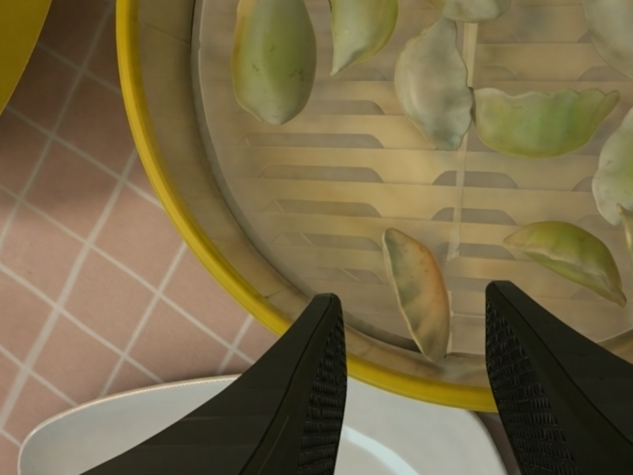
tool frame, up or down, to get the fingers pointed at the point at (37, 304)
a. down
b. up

a

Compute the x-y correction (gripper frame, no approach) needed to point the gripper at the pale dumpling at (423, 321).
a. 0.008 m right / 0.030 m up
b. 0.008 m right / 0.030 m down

b

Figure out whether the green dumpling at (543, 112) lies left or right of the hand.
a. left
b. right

b

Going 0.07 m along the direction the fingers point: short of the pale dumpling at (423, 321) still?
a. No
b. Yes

a

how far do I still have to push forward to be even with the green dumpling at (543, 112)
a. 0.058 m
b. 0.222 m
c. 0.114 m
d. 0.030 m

a

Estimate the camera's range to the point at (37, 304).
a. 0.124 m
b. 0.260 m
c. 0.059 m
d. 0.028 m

b

